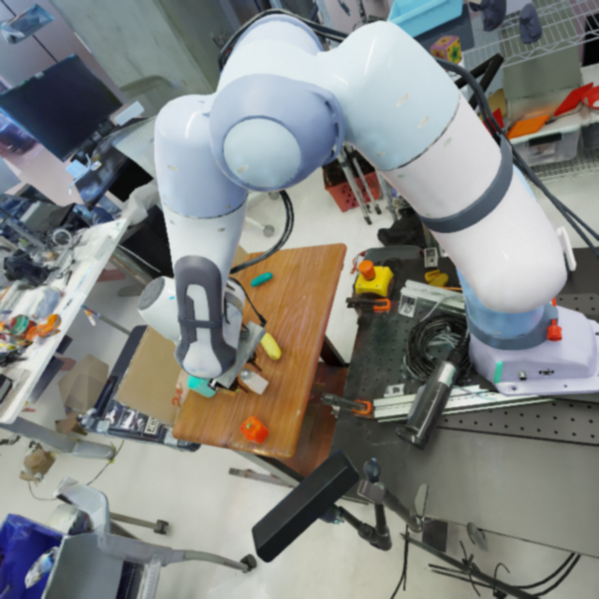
Range to the coiled black cable at [451, 324]? -> 0.842 m or so.
Measured from the camera, is the yellow emergency stop box at [372, 287] farther than the spot at pixel [425, 487]? True or false? -> true
Find the depth of the grey chair at [77, 573]. -> That's 0.953 m.
How far is the spot at pixel [561, 470] from where the picture was taken? -> Close to 0.667 m.
Would the spot at pixel [298, 86] be more than 0.2 m from the camera in this shot? True or false? -> true
Estimate the camera's range to the spot at pixel [394, 215]. -> 2.127 m.
the spot at pixel [530, 492] further than 0.4 m from cam
True or false? -> true
